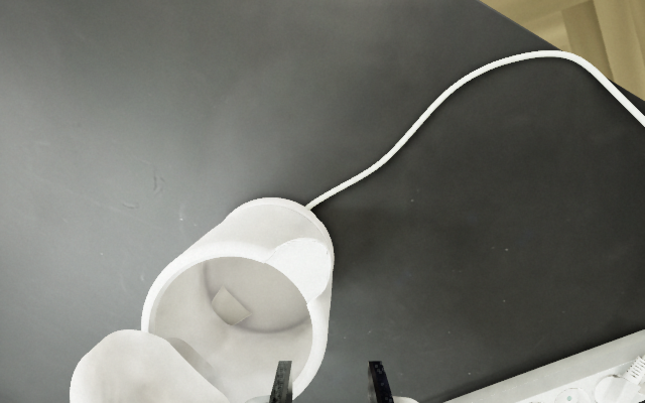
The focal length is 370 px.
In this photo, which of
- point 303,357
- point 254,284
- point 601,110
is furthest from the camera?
point 601,110

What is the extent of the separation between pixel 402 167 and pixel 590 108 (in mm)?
212

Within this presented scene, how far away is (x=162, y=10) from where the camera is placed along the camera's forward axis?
1.259ft

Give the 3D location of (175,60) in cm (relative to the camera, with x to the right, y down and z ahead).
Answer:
(-15.6, -15.0, 38.9)

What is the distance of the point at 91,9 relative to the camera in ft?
1.258

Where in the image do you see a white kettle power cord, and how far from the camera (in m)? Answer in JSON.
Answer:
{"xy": [358, 177], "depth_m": 0.396}

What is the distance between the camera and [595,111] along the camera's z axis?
39.6cm

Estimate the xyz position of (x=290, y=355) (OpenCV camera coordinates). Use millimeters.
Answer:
(-27, 133, 315)

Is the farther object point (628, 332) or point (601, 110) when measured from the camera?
point (628, 332)

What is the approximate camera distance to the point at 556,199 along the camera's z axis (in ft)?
1.330

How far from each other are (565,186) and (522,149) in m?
0.065

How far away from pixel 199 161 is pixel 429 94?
0.261m

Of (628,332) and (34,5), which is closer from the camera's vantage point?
(34,5)

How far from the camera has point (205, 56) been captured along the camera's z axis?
1.275 feet

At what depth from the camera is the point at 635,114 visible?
0.374 m

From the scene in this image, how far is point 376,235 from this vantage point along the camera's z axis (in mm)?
409

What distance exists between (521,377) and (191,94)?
0.486 metres

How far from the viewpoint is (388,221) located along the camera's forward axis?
1.336 feet
